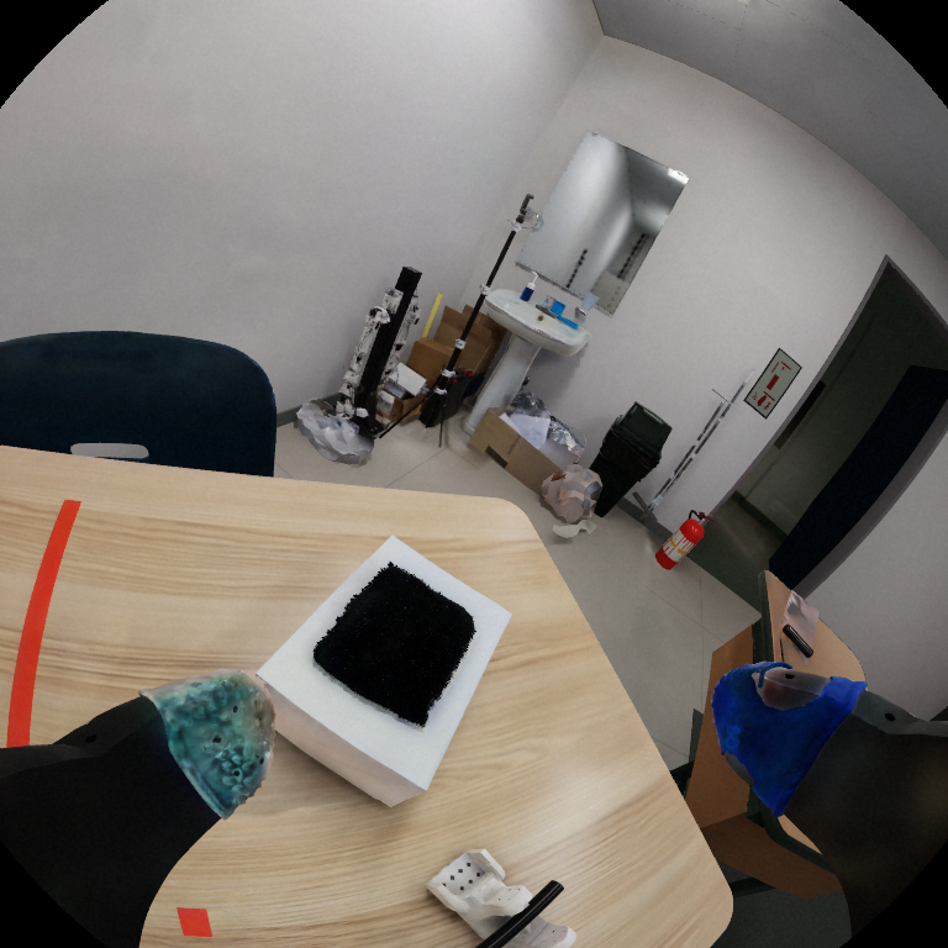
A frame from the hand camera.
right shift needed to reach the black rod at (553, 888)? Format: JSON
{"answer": true}
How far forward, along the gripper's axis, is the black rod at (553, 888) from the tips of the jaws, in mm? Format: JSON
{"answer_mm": 40}
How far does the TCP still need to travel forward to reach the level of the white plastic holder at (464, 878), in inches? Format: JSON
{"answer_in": 2}
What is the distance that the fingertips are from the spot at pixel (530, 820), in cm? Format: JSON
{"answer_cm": 28}
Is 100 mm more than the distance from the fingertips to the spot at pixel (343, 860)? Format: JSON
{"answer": false}
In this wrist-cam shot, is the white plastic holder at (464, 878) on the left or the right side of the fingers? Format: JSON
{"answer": "left"}
